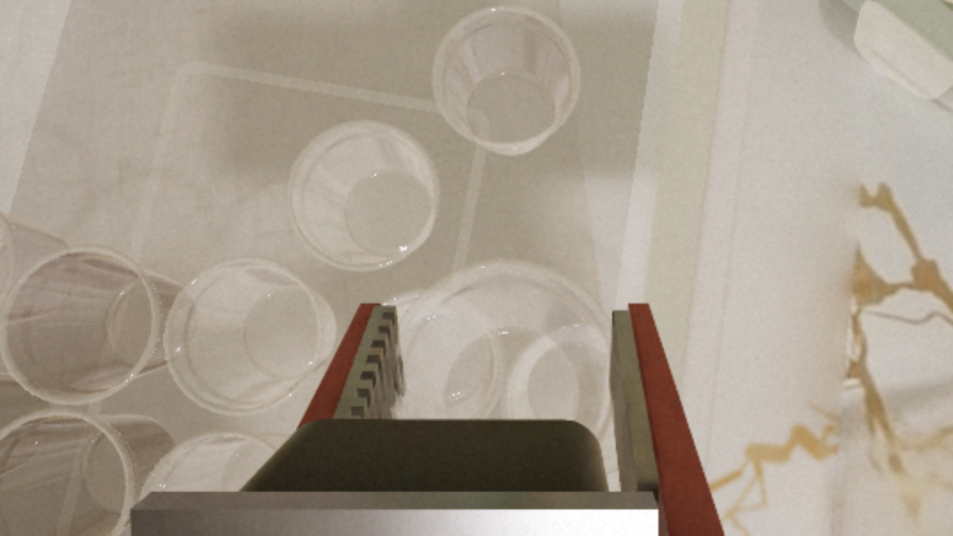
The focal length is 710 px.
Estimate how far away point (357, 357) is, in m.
0.12
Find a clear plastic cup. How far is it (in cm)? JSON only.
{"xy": [385, 212], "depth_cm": 24.5}
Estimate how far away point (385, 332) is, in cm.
12.5
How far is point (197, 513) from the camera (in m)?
0.04
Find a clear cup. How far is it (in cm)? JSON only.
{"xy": [112, 339], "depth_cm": 23.8}
